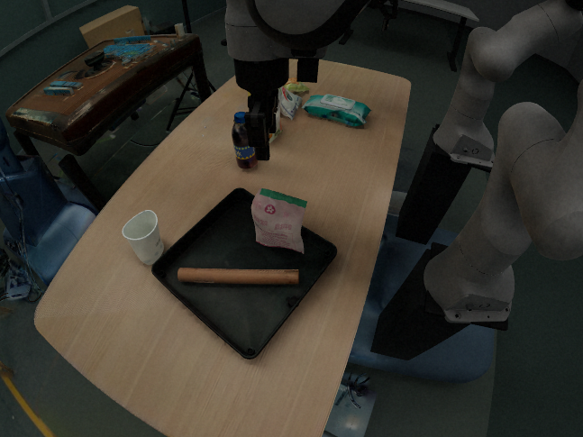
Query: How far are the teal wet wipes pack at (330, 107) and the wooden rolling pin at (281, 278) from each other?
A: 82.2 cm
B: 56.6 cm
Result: B
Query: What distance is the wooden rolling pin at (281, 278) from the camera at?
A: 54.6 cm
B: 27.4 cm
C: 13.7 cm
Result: A
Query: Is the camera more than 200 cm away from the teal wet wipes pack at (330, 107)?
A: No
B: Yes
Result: A
